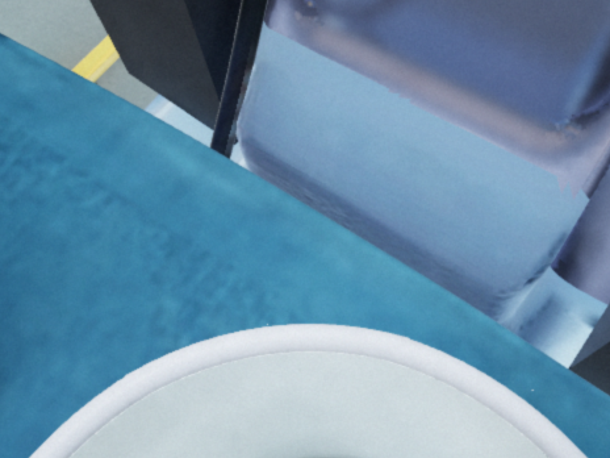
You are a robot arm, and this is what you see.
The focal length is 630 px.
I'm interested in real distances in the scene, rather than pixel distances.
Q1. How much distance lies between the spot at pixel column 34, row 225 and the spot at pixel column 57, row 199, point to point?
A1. roughly 0.4 in

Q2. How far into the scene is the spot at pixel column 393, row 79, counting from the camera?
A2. roughly 16.2 in

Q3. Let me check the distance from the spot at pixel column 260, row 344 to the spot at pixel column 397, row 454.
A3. roughly 2.2 in

